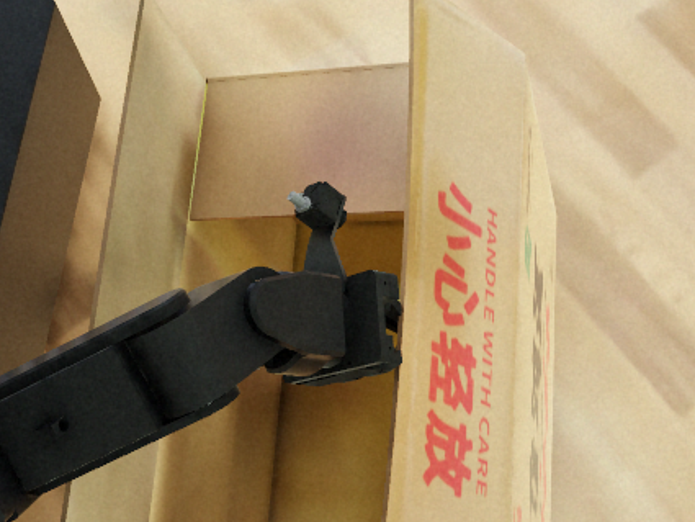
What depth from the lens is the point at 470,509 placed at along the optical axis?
0.951m

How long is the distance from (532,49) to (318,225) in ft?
2.501

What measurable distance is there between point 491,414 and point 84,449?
34.9 centimetres

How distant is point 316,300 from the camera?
0.844m

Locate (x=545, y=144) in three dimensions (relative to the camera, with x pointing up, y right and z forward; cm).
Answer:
(13.8, 23.6, 154.8)

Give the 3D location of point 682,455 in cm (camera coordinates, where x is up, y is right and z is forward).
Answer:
(-21.1, 36.1, 139.1)

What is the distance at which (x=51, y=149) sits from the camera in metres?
1.414

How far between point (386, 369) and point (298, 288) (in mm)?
102

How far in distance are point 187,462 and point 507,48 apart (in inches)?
18.45

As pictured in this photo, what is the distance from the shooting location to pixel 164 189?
1.116 meters

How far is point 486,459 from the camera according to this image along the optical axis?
38.60 inches

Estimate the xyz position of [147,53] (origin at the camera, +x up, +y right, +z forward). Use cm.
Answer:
(17.9, -17.2, 108.9)

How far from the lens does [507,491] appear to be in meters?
0.994

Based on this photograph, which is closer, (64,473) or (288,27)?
(64,473)

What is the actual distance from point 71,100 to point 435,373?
27.61 inches

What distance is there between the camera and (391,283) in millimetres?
886

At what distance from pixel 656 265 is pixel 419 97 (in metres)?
0.568

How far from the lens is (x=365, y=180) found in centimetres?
114.0

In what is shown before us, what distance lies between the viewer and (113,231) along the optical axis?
1011mm
